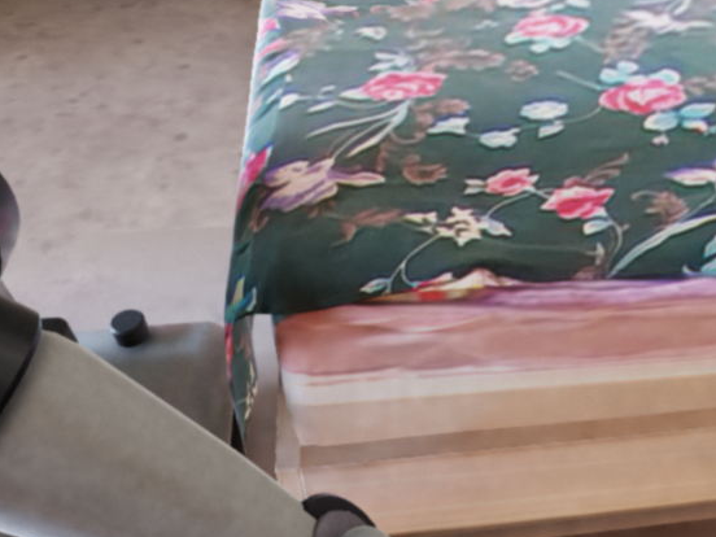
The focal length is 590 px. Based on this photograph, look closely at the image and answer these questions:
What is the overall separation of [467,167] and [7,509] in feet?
1.34

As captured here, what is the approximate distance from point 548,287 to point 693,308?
4.80 inches

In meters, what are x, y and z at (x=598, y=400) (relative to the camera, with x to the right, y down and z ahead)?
(0.226, 0.123, 0.536)

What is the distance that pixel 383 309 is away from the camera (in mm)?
435

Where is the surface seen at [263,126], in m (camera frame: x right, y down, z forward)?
(-0.090, -0.139, 0.585)

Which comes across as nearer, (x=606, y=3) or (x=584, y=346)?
(x=584, y=346)

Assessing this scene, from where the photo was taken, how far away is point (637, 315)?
0.45 meters

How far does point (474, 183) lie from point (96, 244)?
0.89 metres

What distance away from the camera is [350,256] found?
0.45 m

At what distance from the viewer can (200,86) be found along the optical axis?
160.3 centimetres

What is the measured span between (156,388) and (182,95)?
107.0 cm

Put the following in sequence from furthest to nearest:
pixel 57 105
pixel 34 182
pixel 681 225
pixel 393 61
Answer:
pixel 57 105
pixel 34 182
pixel 393 61
pixel 681 225

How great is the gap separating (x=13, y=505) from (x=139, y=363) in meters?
0.50

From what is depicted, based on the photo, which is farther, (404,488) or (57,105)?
(57,105)

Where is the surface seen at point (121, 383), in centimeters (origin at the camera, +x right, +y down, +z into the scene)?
(-10.6, 5.2, 27.8)

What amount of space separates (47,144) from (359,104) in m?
1.08

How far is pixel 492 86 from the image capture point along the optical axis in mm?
630

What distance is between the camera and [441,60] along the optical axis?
2.209 feet

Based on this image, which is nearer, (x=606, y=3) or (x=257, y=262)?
(x=257, y=262)

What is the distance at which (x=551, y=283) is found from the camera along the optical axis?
444mm

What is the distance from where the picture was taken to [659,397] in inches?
21.35

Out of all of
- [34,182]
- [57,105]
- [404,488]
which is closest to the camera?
[404,488]

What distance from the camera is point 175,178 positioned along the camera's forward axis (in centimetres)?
131.5
